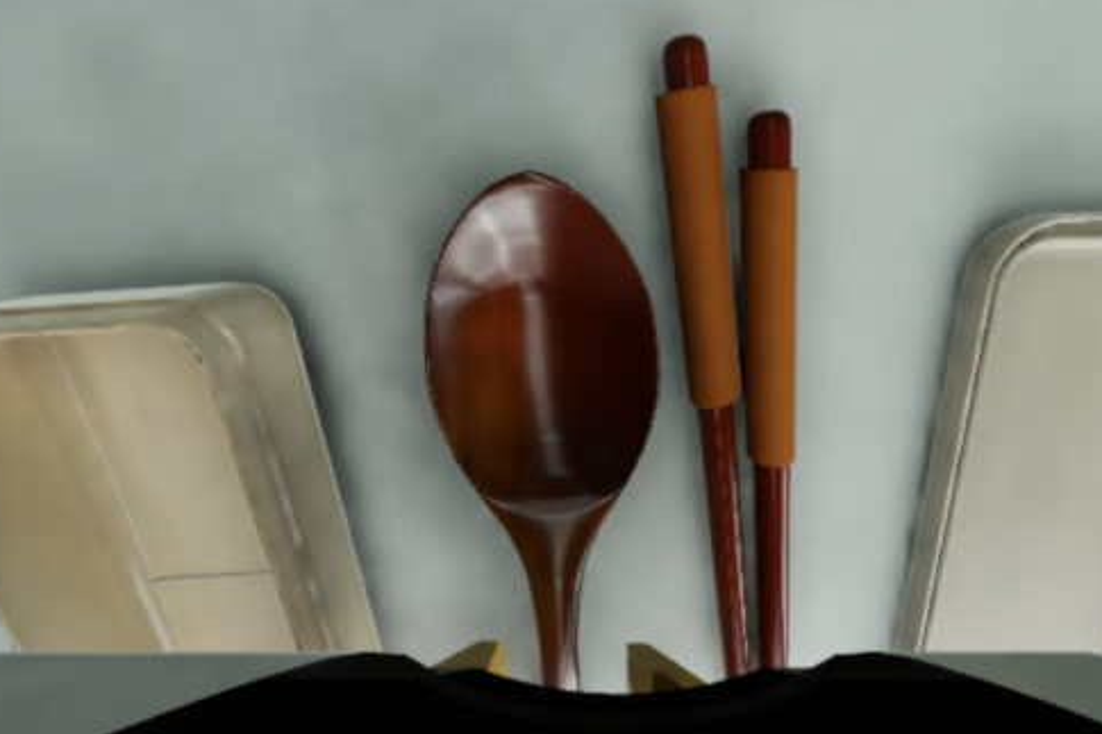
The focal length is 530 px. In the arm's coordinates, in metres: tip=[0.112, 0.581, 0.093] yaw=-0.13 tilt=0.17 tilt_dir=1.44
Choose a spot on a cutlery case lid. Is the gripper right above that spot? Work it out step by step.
Cutlery case lid: pixel (1039, 478)
Going straight down, the gripper lands at: (565, 635)
Gap right in the picture: about 0.096 m
Gap up in the picture: about 0.033 m
Picture right, in the arm's axes = (cos(yaw), sin(yaw)) = (cos(-0.13), sin(-0.13)) = (0.992, -0.130)
Picture up, in the arm's axes = (-sin(yaw), cos(yaw)) = (0.130, 0.992)
Move = gap right * picture right + gap up * picture up = 0.096 * (0.992, -0.130) + 0.033 * (0.130, 0.992) = (0.100, 0.020) m
Target = tip + move = (0.112, 0.581) + (0.100, 0.020) = (0.212, 0.601) m
Length of the move = sqrt(0.100^2 + 0.020^2) = 0.102 m
Lined up (within 0.02 m)? 0.102 >= 0.02, so no
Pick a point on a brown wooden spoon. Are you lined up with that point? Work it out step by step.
Brown wooden spoon: pixel (535, 287)
Going straight down, the gripper lands at: (565, 635)
Gap right in the picture: about -0.004 m
Gap up in the picture: about 0.072 m
Picture right, in the arm's axes = (cos(yaw), sin(yaw)) = (cos(-0.13), sin(-0.13)) = (0.992, -0.130)
Picture up, in the arm's axes = (-sin(yaw), cos(yaw)) = (0.130, 0.992)
Move = gap right * picture right + gap up * picture up = -0.004 * (0.992, -0.130) + 0.072 * (0.130, 0.992) = (0.005, 0.072) m
Target = tip + move = (0.112, 0.581) + (0.005, 0.072) = (0.117, 0.653) m
Length of the move = sqrt(0.005^2 + 0.072^2) = 0.072 m
Lined up (within 0.02 m)? 0.072 >= 0.02, so no
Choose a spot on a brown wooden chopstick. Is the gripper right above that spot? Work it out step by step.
Brown wooden chopstick: pixel (698, 257)
Going straight down, the gripper lands at: (565, 635)
Gap right in the picture: about 0.024 m
Gap up in the picture: about 0.078 m
Picture right, in the arm's axes = (cos(yaw), sin(yaw)) = (cos(-0.13), sin(-0.13)) = (0.992, -0.130)
Picture up, in the arm's axes = (-sin(yaw), cos(yaw)) = (0.130, 0.992)
Move = gap right * picture right + gap up * picture up = 0.024 * (0.992, -0.130) + 0.078 * (0.130, 0.992) = (0.034, 0.074) m
Target = tip + move = (0.112, 0.581) + (0.034, 0.074) = (0.146, 0.655) m
Length of the move = sqrt(0.034^2 + 0.074^2) = 0.081 m
Lined up (within 0.02 m)? 0.081 >= 0.02, so no
